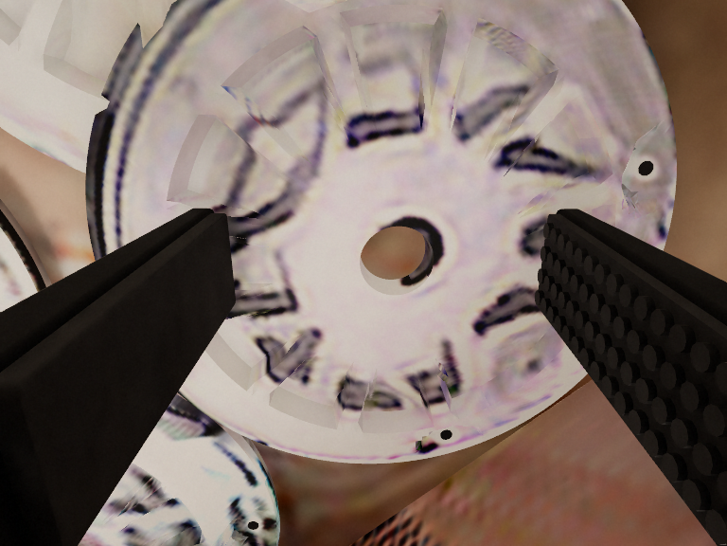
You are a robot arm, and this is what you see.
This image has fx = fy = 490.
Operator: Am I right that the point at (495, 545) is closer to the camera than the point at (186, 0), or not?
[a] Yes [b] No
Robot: b
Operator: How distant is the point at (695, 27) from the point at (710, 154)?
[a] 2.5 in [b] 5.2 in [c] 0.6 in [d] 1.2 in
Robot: d
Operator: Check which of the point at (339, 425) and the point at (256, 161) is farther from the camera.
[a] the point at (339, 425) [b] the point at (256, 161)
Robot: a
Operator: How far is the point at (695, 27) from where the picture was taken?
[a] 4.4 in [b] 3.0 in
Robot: a
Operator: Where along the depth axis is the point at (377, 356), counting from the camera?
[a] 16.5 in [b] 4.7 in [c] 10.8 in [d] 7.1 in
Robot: b
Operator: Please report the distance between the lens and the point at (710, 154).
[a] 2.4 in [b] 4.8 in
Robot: b
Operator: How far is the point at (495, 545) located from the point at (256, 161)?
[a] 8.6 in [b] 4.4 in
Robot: b
